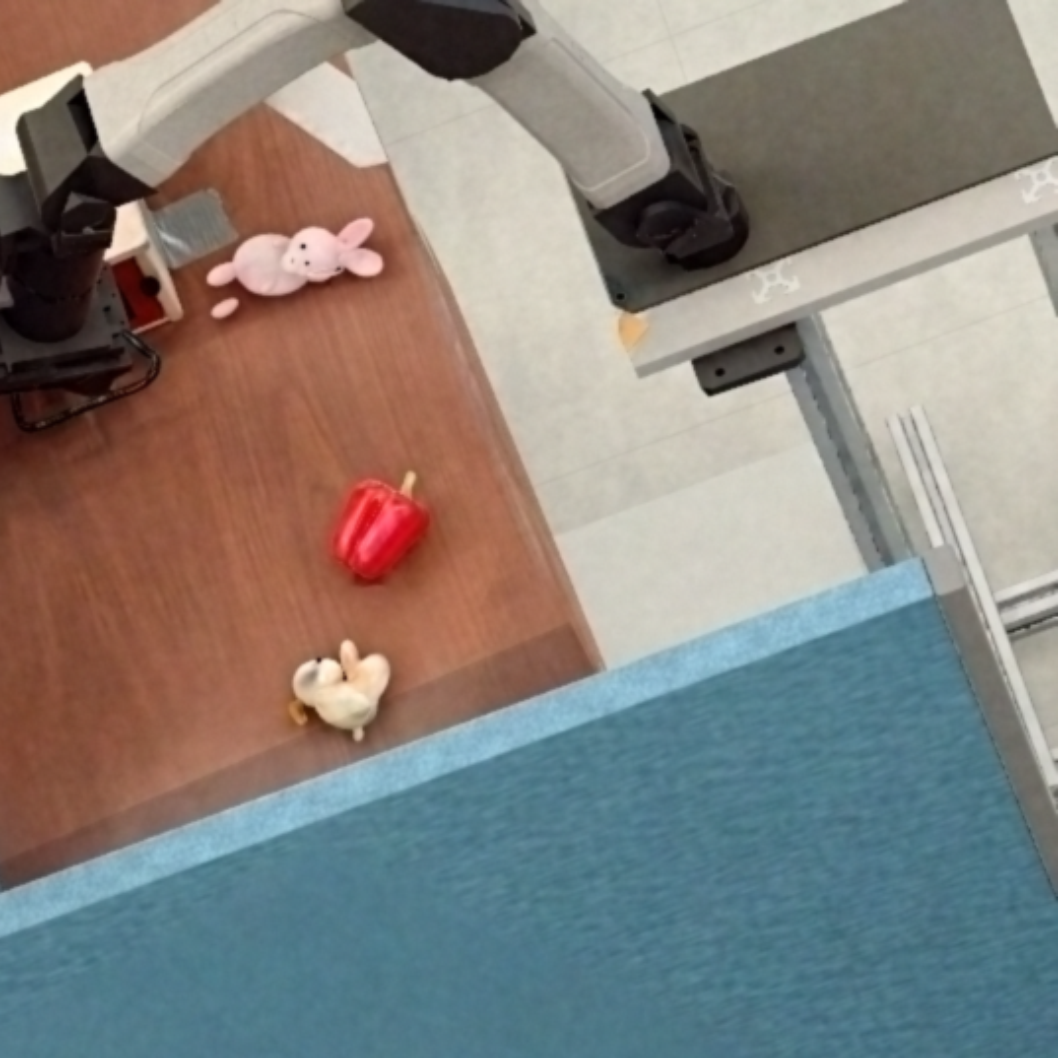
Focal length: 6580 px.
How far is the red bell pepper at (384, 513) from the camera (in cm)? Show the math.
Real size: about 7.0 cm
Opposite edges: (339, 563), (413, 484)
Size in the image = sqrt((413 - 339)^2 + (563 - 484)^2) = 108 px
Distance = focal length * real size / size in the image = 6580 * 7.0 / 108 = 426.5 cm
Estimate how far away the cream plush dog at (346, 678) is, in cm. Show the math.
Real size: about 6.7 cm
Opposite edges: (290, 707), (386, 659)
Size in the image = sqrt((386 - 290)^2 + (707 - 659)^2) = 107 px
Distance = focal length * real size / size in the image = 6580 * 6.7 / 107 = 412.0 cm
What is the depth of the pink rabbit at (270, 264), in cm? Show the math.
Real size: about 10.4 cm
Opposite edges: (208, 274), (366, 249)
Size in the image = sqrt((366 - 208)^2 + (274 - 249)^2) = 160 px
Distance = focal length * real size / size in the image = 6580 * 10.4 / 160 = 427.7 cm
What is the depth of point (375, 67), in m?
5.278
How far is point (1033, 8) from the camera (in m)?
5.114
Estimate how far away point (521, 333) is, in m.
5.115
